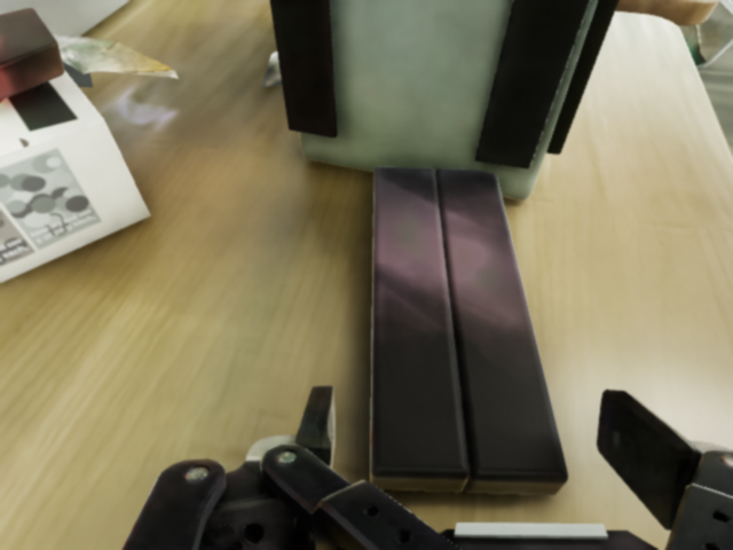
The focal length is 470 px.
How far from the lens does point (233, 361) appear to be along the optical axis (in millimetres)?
195

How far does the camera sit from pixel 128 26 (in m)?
0.39

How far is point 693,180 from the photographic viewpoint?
0.884ft

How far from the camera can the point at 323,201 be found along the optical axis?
25.7 cm

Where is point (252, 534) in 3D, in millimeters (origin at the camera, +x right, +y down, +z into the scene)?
(-25, 57, 105)

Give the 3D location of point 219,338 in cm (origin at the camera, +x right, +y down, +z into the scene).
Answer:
(-6.3, 2.7, 20.2)

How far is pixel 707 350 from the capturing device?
0.20 m

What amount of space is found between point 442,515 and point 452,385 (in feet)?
0.14

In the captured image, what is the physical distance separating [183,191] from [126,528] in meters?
0.17

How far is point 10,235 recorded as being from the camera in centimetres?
20.9

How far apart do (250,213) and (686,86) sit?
1.036ft

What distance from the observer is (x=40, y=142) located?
0.636 ft

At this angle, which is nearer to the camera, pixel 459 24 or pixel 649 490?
pixel 649 490

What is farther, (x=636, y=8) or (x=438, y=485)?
(x=636, y=8)

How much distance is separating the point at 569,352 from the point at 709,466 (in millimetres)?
95

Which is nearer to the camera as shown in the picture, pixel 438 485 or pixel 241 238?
pixel 438 485

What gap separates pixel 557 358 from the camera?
0.646 feet
